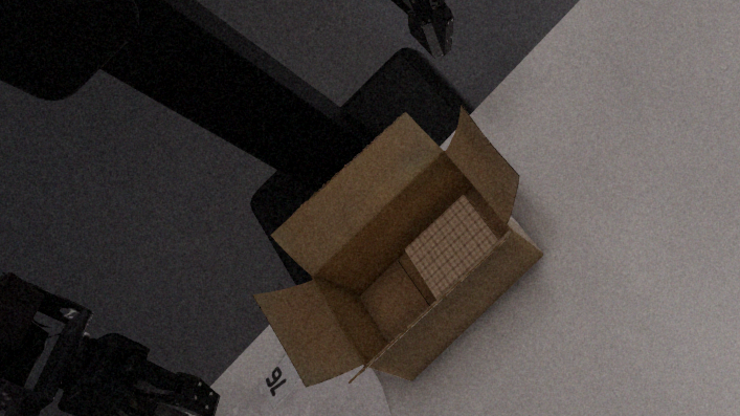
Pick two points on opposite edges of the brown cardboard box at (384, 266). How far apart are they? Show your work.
Physical size ≈ 31.7 cm
Edges: (288, 356), (503, 158)
Size in pixels = √((503 − 288)² + (356 − 158)²) = 292 px
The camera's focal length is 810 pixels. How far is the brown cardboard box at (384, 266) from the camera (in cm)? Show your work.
Distance from the camera = focal length × physical size ÷ size in pixels = 810 × 31.7 ÷ 292 = 87.9 cm
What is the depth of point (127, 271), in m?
2.450
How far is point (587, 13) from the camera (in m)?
1.072
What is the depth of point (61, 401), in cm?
77.4
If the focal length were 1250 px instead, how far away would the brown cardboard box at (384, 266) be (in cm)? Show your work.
Distance from the camera = focal length × physical size ÷ size in pixels = 1250 × 31.7 ÷ 292 = 135.7 cm
